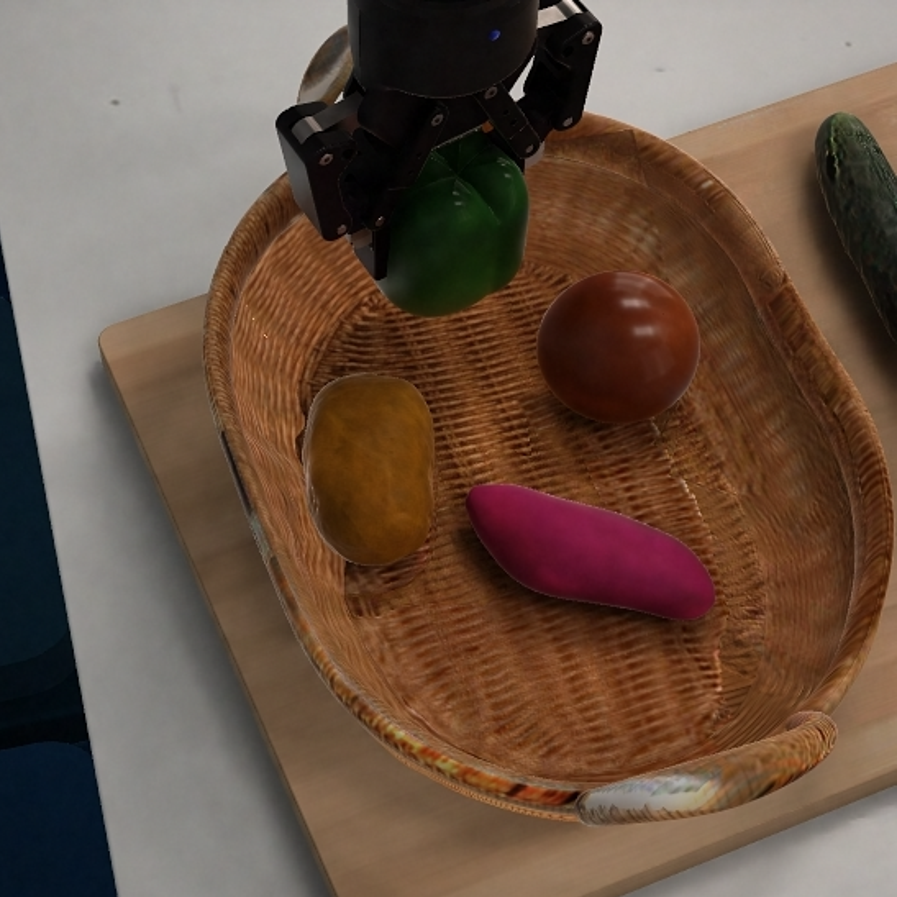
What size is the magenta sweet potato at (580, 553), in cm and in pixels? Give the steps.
Physical span ~ 10.9 cm
Opposite edges: (470, 523), (714, 590)
Span in pixels = sqrt((714 - 470)**2 + (590 - 523)**2) = 253 px
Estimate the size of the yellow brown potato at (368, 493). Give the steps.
Physical span ~ 8.8 cm
Opposite edges: (368, 372), (368, 565)
Span in pixels = 565 - 372 = 193 px
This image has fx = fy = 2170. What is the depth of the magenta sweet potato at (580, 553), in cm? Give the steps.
Depth = focal length * physical span / span in pixels = 2170 * 10.9 / 253 = 93.5 cm
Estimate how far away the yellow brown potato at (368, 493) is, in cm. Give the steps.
Depth = focal length * physical span / span in pixels = 2170 * 8.8 / 193 = 98.9 cm
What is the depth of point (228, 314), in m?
0.963
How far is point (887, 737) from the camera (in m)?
0.924
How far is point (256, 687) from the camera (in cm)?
94.3
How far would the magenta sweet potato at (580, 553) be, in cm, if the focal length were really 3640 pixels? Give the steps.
Depth = focal length * physical span / span in pixels = 3640 * 10.9 / 253 = 156.8 cm
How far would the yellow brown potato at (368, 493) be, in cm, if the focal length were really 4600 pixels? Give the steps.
Depth = focal length * physical span / span in pixels = 4600 * 8.8 / 193 = 209.7 cm
